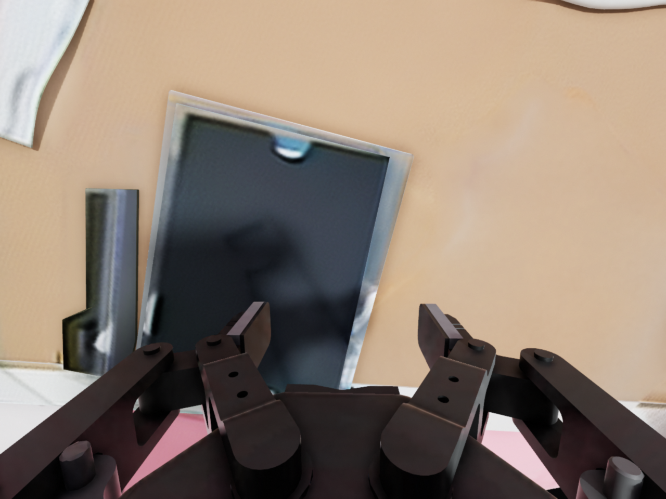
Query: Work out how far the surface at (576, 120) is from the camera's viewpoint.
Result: roughly 217 mm
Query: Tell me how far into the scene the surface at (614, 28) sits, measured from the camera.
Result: roughly 205 mm
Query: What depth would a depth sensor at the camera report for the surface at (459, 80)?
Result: roughly 210 mm
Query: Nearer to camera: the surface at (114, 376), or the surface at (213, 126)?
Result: the surface at (114, 376)
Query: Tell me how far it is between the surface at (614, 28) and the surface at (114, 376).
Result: roughly 337 mm
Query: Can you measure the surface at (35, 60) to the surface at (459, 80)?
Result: roughly 275 mm
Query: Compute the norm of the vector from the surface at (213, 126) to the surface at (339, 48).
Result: roughly 99 mm
